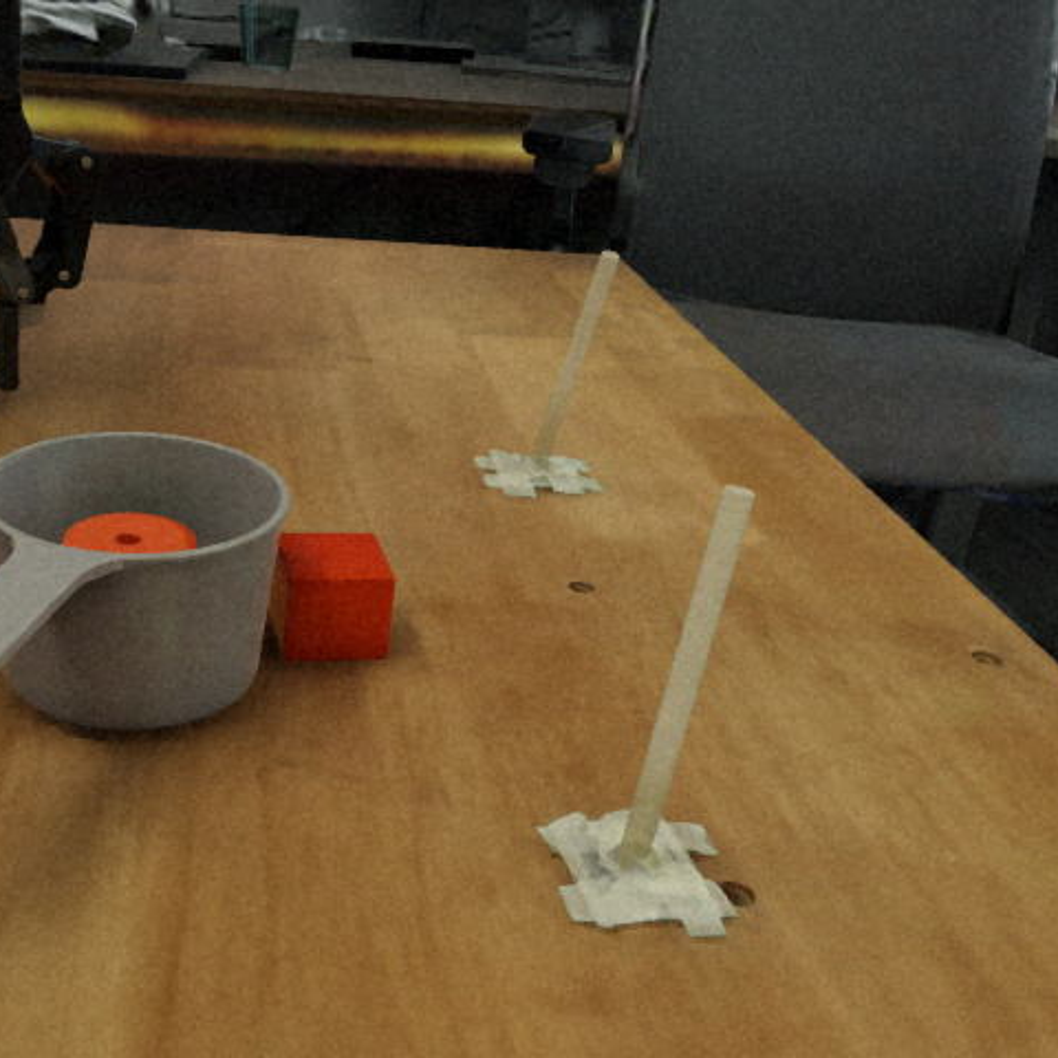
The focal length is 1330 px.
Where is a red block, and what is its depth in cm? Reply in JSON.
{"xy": [327, 609], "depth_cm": 40.0}
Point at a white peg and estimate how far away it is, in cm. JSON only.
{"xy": [649, 871], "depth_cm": 32.2}
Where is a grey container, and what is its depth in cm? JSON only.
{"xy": [122, 638], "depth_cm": 34.5}
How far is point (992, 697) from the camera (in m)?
0.421
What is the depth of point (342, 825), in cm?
33.7
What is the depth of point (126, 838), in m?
0.326
